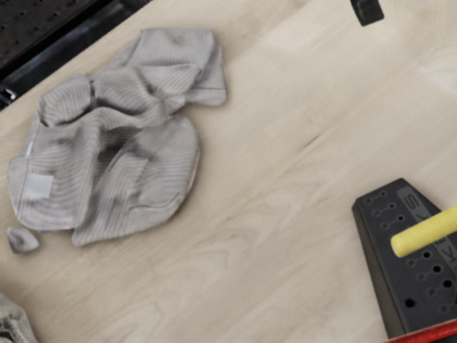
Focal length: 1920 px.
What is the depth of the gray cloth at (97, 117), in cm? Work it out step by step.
True size ≈ 16.2 cm
Endpoints: (44, 92), (197, 164)
Apparent size = √((197 - 44)² + (164 - 92)²) = 169 px
Depth = focal length × true size / apparent size = 1920 × 16.2 / 169 = 184.0 cm
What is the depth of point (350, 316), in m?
1.704
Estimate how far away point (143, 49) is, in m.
1.849
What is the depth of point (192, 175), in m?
1.775
